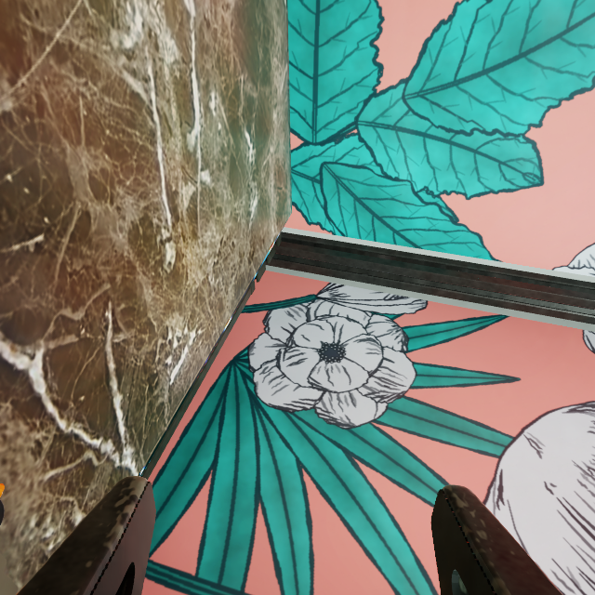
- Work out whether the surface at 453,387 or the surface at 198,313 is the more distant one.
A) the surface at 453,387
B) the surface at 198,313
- A
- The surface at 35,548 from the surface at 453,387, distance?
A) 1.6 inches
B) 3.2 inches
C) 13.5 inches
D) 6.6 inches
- C
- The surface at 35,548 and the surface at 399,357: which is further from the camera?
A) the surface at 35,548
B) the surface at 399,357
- B
